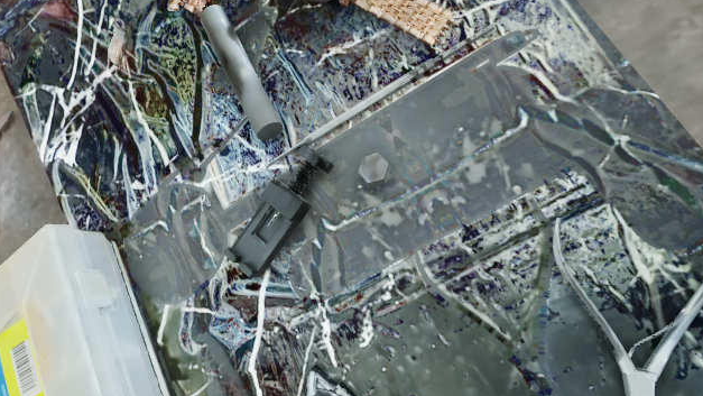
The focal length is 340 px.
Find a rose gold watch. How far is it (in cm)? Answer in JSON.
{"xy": [416, 15], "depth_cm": 19.0}
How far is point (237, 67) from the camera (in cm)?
20.6
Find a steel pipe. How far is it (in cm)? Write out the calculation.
Location: (249, 90)
Edge pixels: (207, 6), (273, 137)
Size in the image = sqrt((273 - 207)^2 + (137 - 6)^2) = 147 px
True size: about 9.6 cm
Distance from the camera = focal length * true size / size in the image = 340 * 9.6 / 147 = 22.2 cm
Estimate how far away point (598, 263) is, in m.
0.162
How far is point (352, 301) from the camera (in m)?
0.195
